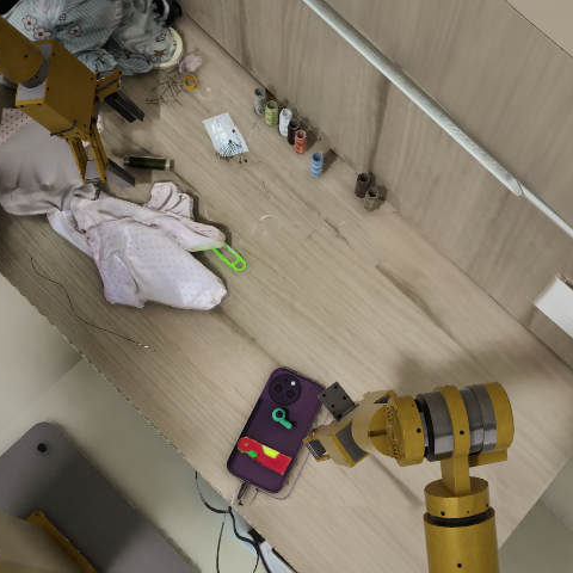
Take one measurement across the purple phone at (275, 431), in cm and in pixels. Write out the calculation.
Physical span ≈ 15.1 cm
Opposite edges: (250, 483), (303, 377)
Span in the image = √((303 - 250)² + (483 - 377)²) = 119 px
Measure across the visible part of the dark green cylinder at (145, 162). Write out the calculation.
Physical span ≈ 6.3 cm
Opposite edges: (124, 161), (170, 164)
Span in the image = √((170 - 124)² + (164 - 161)²) = 46 px
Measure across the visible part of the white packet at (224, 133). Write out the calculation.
Physical span ≈ 6.3 cm
Opposite edges: (216, 115), (234, 155)
Span in the image = √((234 - 216)² + (155 - 115)²) = 44 px
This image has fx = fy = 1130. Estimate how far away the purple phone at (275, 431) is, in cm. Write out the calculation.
Depth = focal length · physical span / span in the image = 1130 · 15.1 / 119 = 143.4 cm
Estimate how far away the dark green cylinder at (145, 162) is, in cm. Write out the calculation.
Depth = focal length · physical span / span in the image = 1130 · 6.3 / 46 = 154.8 cm
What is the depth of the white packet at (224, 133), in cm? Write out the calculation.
Depth = focal length · physical span / span in the image = 1130 · 6.3 / 44 = 161.8 cm
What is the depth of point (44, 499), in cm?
211.0
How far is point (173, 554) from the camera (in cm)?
209.9
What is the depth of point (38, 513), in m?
2.09
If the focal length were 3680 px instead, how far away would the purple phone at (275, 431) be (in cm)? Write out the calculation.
Depth = focal length · physical span / span in the image = 3680 · 15.1 / 119 = 467.0 cm
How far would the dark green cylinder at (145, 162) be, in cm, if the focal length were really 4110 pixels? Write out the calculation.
Depth = focal length · physical span / span in the image = 4110 · 6.3 / 46 = 562.9 cm
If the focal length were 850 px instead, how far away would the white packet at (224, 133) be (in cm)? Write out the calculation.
Depth = focal length · physical span / span in the image = 850 · 6.3 / 44 = 121.7 cm
